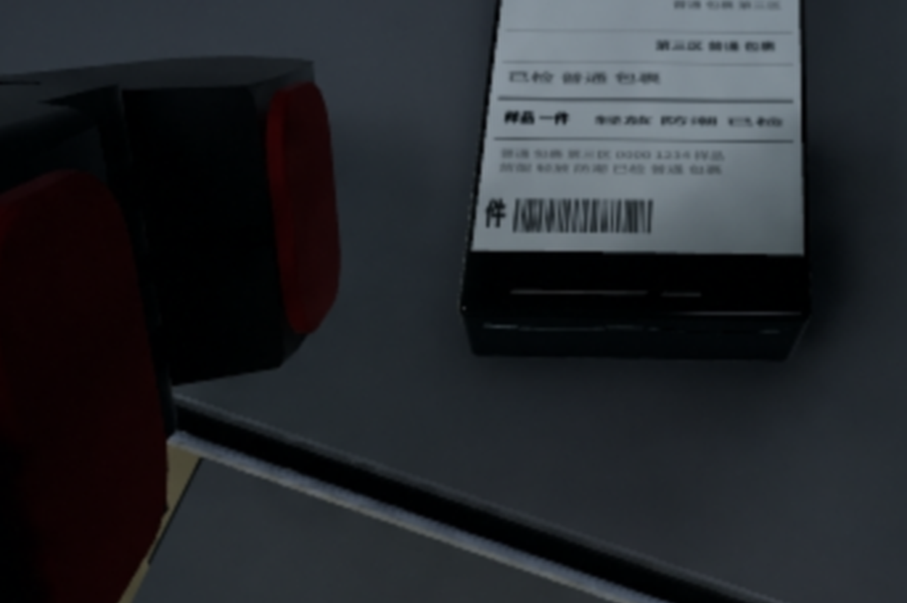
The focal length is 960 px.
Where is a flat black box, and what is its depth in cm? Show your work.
Pixel: (672, 88)
Endpoints: (478, 141), (805, 141)
Span in the image = 805 - 478 = 327 px
Actual span ≈ 8.1 cm
Distance from the camera = focal length · actual span / span in the image = 960 · 8.1 / 327 = 23.8 cm
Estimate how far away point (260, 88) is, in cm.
12.3
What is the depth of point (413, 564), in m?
0.71
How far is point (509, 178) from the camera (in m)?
0.23
